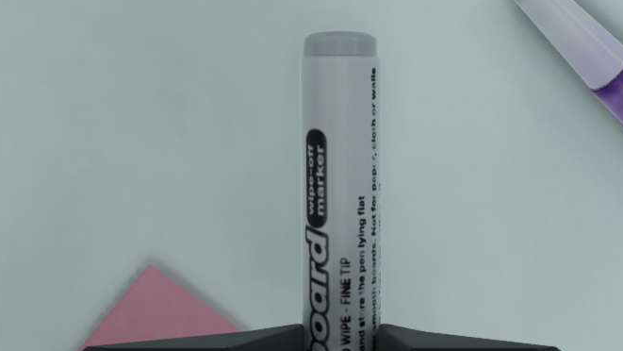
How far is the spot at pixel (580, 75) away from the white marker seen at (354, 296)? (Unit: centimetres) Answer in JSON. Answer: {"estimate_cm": 10.2}
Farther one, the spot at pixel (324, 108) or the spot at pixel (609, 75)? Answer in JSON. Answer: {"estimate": "spot at pixel (609, 75)"}
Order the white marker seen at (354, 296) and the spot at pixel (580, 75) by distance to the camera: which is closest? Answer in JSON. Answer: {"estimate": "white marker seen at (354, 296)"}
